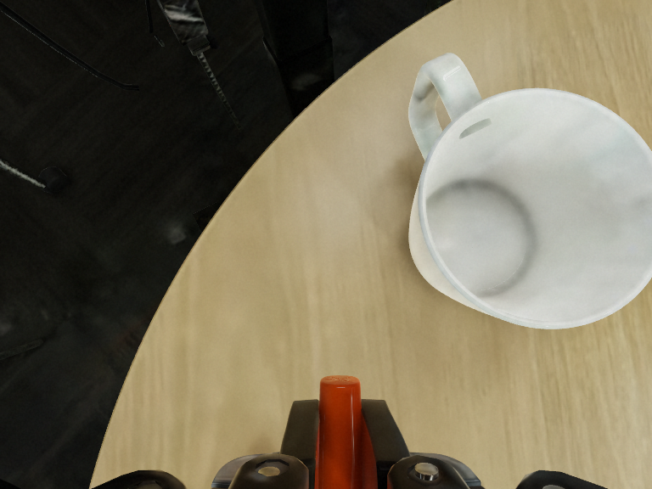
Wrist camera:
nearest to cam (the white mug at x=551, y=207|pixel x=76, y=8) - The white mug at x=551, y=207
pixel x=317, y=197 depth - 24.6 centimeters
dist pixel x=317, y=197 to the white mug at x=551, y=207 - 13.1 centimeters
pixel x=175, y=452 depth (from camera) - 22.7 centimeters
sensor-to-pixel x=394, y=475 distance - 6.5 centimeters
